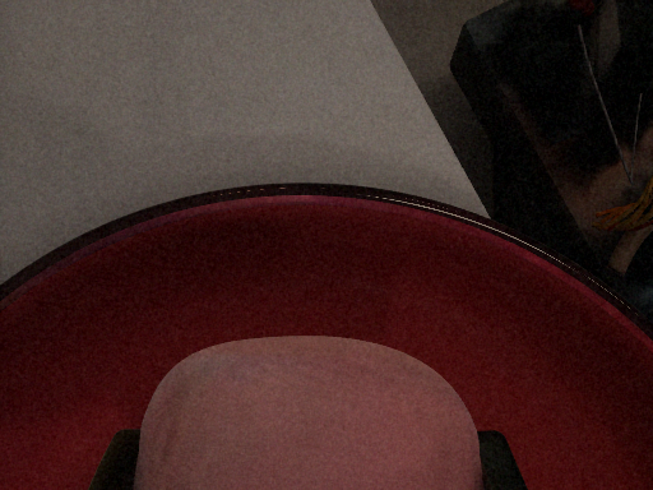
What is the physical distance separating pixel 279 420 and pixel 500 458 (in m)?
0.05

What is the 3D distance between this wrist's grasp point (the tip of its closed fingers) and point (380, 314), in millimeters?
66

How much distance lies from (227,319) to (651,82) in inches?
20.58

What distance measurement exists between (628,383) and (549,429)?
2.9 centimetres

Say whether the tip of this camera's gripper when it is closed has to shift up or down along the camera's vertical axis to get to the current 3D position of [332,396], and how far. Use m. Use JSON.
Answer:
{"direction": "up", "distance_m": 0.021}

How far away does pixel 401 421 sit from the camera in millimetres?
127

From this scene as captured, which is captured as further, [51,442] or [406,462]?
[51,442]

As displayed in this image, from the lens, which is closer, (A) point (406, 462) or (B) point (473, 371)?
(A) point (406, 462)

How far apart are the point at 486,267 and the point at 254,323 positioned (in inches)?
2.68

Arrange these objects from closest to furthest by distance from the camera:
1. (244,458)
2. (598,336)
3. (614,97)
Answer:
(244,458) < (598,336) < (614,97)

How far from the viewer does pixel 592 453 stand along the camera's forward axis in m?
0.21

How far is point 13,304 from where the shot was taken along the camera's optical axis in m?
0.19

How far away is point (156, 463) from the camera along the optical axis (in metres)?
0.13

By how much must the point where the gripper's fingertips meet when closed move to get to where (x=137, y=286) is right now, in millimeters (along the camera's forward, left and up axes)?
(45, 48, 35)

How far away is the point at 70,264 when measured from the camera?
0.615 feet

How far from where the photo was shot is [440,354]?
0.22 metres

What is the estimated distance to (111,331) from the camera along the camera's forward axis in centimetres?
21.2

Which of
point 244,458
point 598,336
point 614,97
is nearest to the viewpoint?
point 244,458

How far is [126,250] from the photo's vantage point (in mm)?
192

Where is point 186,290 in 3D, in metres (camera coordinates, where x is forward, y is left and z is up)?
(0.212, 0.039, -0.013)

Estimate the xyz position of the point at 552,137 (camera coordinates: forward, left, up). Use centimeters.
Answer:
(60.4, -18.0, 8.6)

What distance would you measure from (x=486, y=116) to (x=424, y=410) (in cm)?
58.8

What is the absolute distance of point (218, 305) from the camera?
0.22 metres

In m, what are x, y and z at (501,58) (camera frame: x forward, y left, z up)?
(0.613, -0.141, 0.150)

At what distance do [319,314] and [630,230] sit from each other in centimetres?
40.1

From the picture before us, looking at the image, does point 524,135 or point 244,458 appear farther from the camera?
point 524,135

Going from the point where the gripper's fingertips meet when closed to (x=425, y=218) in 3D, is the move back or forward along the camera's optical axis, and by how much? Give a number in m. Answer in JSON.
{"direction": "forward", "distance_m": 0.028}
